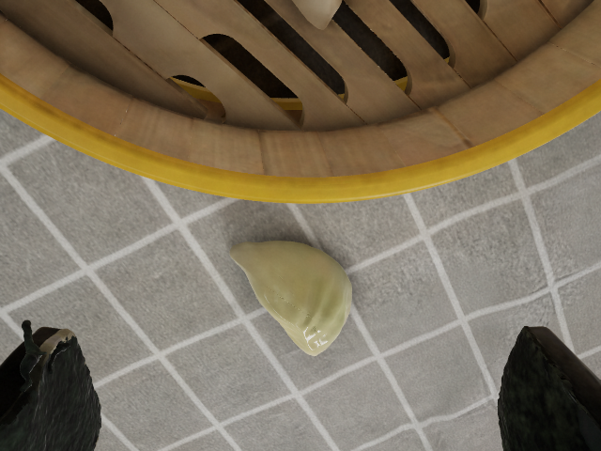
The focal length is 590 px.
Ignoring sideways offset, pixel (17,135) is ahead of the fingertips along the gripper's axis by 4 in.
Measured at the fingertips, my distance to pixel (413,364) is 7 in.
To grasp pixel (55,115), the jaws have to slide left.
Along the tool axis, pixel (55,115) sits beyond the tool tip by 2 in.
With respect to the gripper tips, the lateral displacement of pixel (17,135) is 4 in to the left.
